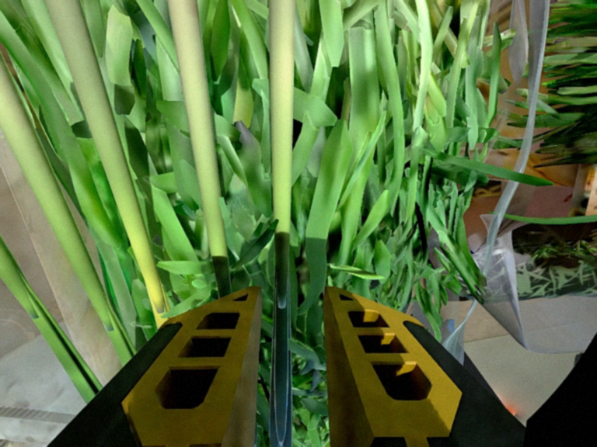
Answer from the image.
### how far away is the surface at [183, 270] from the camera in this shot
9.1 cm

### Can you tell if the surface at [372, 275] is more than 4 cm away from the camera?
Yep

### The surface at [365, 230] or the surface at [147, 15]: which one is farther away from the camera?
The surface at [365, 230]

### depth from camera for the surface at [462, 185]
14.8 cm

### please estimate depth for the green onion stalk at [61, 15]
5.8 cm

